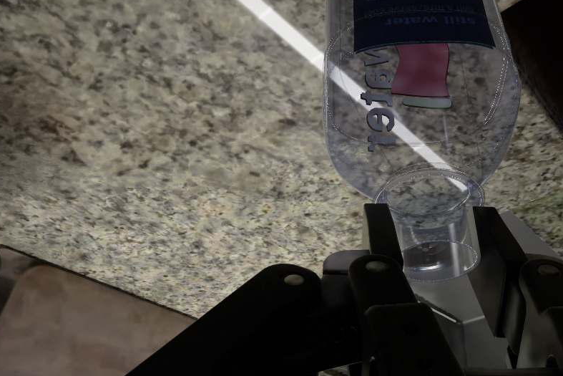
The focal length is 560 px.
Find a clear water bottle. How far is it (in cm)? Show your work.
Position in the image: (433, 1)
Opposite edges: (322, 97), (520, 97)
Size in pixels = 520 - 322 = 198 px
Physical size ≈ 5.9 cm
Distance = focal length × physical size / size in pixels = 560 × 5.9 / 198 = 16.7 cm
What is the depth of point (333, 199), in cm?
53.0
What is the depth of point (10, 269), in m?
0.604
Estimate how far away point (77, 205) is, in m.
0.541
